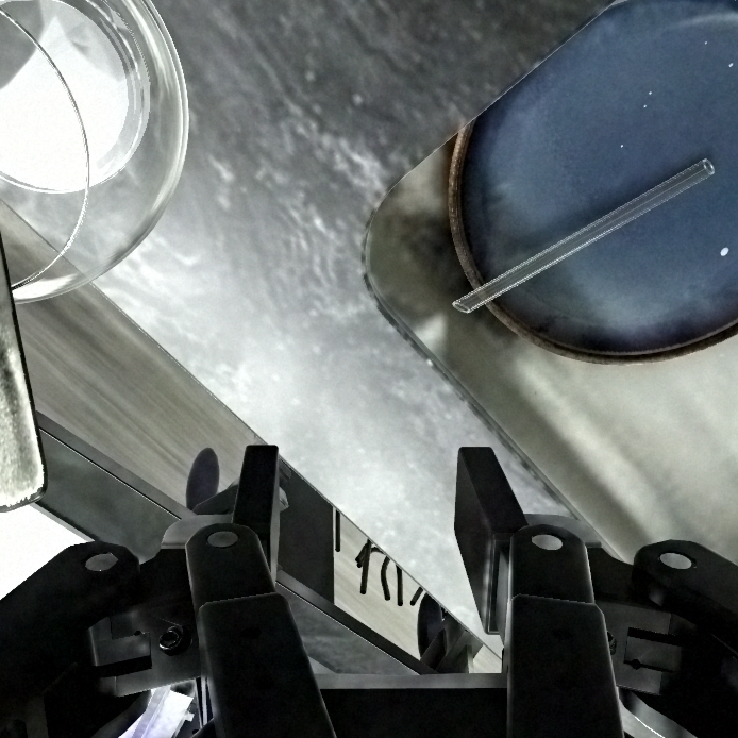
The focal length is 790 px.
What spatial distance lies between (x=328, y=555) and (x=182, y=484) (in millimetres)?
705

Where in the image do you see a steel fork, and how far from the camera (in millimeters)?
(4,438), 204 millimeters

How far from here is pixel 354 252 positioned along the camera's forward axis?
12.83 inches

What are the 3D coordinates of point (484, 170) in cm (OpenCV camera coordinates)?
(6.3, -10.9, 43.8)

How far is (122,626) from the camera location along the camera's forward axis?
11.8cm

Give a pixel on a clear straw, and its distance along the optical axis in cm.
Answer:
(514, 280), 44.8 cm

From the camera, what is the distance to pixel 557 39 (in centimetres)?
28.9

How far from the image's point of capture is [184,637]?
0.413 ft

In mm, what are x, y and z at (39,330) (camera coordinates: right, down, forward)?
(-548, -65, 1279)

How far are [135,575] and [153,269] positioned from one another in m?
0.227

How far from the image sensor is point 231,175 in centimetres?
30.8

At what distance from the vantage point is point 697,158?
44.3 cm

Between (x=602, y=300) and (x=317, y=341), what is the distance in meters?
0.214

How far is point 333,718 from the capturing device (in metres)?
0.095

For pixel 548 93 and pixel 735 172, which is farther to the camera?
pixel 735 172

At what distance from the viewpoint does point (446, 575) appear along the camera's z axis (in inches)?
16.26

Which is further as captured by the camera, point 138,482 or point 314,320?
point 138,482

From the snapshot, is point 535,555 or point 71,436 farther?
point 71,436
